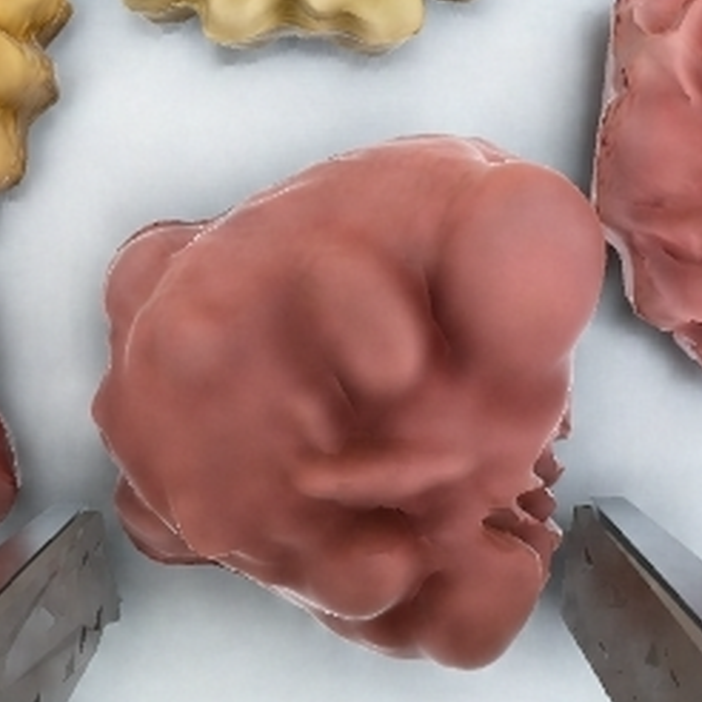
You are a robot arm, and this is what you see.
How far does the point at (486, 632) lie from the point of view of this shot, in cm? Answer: 4.3 cm.
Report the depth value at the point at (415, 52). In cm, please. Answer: 6.1 cm.
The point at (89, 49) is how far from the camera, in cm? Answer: 6.1 cm.
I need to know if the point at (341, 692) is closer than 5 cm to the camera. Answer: No.
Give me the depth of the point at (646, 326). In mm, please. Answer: 65 mm.
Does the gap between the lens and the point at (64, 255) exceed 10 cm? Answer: No.
